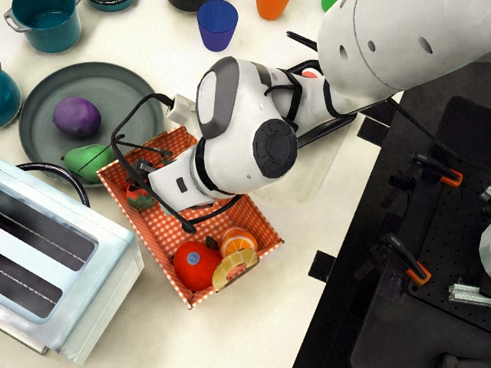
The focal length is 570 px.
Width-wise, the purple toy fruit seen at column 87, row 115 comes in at 74 mm.
